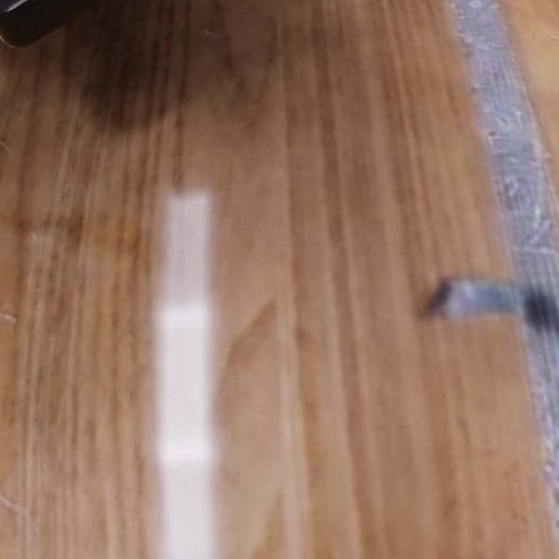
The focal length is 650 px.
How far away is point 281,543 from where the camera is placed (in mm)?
158

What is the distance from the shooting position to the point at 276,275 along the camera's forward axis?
0.634 feet

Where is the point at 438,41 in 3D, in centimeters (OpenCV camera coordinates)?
(5.6, -9.1, 23.0)

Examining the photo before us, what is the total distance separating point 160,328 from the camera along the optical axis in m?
0.19

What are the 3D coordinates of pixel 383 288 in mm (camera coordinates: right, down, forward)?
(30, 2, 187)

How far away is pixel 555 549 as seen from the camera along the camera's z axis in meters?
0.15

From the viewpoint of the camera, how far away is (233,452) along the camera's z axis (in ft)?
0.56

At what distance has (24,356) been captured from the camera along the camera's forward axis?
0.636 feet

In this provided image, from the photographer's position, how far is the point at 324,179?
0.678 ft

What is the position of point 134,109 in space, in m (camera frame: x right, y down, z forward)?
(-0.054, -0.064, 0.233)

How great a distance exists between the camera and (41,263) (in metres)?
0.21

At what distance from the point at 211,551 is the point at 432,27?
0.20 meters

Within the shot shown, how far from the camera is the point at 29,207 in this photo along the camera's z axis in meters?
0.22
